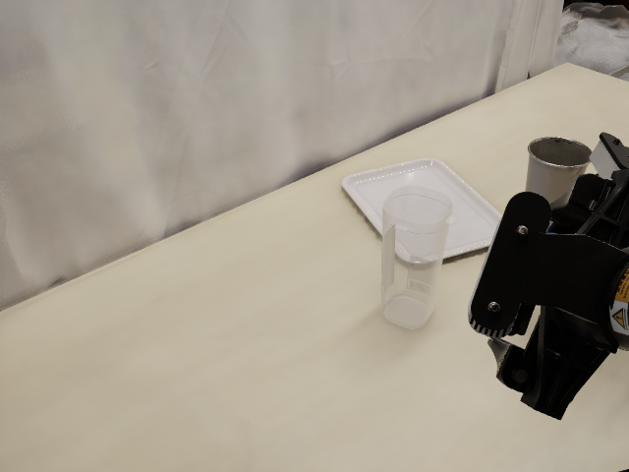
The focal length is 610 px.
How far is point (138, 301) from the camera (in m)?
0.813
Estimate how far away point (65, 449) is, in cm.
63.4
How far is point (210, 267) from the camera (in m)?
0.866
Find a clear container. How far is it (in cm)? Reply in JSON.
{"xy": [405, 241], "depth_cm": 67.6}
